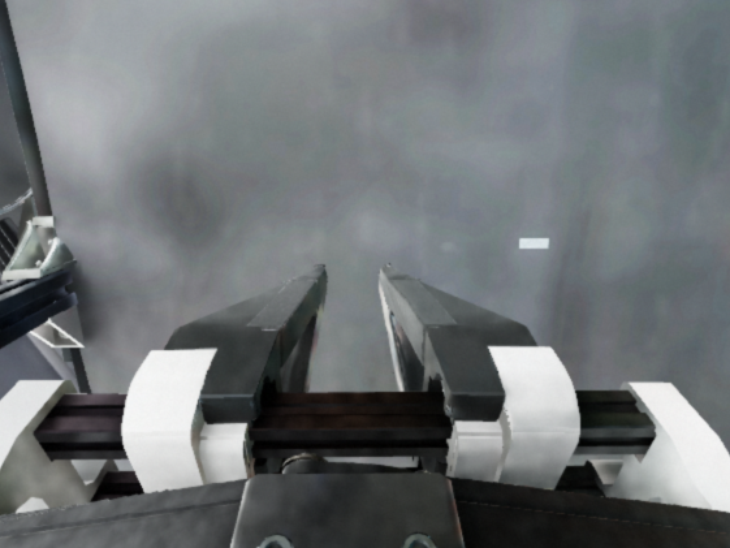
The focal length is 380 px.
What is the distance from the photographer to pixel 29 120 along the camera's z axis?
0.197m

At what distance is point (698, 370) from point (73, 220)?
39.3 centimetres

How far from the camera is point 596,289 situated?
0.774 ft

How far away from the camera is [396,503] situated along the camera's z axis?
49mm

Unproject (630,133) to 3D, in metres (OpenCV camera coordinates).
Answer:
(0.145, -0.077, 0.209)

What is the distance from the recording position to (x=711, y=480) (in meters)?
0.075

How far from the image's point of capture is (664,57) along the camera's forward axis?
199mm

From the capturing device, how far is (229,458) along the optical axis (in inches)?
3.10

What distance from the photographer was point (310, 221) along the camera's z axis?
21.7cm

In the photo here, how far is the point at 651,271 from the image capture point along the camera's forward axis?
234 millimetres

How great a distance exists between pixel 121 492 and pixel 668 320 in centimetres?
29.1

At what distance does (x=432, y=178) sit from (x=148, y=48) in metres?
0.160

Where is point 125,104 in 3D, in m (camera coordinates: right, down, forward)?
(-0.125, -0.088, 0.196)

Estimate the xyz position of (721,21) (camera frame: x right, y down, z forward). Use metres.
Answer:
(0.183, -0.130, 0.195)

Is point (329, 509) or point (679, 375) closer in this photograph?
point (329, 509)

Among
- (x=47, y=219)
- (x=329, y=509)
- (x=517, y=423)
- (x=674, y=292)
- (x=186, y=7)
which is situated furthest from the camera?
(x=674, y=292)

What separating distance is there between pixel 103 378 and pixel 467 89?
27.5 cm

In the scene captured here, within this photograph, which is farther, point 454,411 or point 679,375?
point 679,375

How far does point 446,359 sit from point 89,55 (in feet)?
0.748

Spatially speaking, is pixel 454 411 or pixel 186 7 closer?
pixel 454 411

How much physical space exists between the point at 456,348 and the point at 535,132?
0.169 meters

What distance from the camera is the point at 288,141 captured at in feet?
0.669

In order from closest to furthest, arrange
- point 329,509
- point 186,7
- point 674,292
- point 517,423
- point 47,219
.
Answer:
1. point 329,509
2. point 517,423
3. point 186,7
4. point 47,219
5. point 674,292
